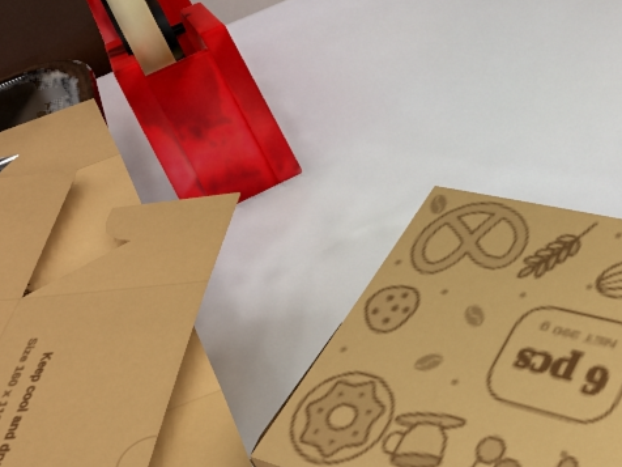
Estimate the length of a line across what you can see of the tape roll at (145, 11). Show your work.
Real span ≈ 2.4 cm
Opposite edges: (115, 29), (160, 6)
Span in the image = √((160 − 115)² + (29 − 6)²) = 51 px
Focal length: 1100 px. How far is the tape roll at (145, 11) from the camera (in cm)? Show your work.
Distance from the camera = focal length × real span / span in the image = 1100 × 2.4 / 51 = 51.8 cm
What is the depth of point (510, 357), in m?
0.345
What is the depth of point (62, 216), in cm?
46.4
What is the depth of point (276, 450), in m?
0.341
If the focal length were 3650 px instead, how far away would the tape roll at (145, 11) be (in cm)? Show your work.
Distance from the camera = focal length × real span / span in the image = 3650 × 2.4 / 51 = 171.8 cm
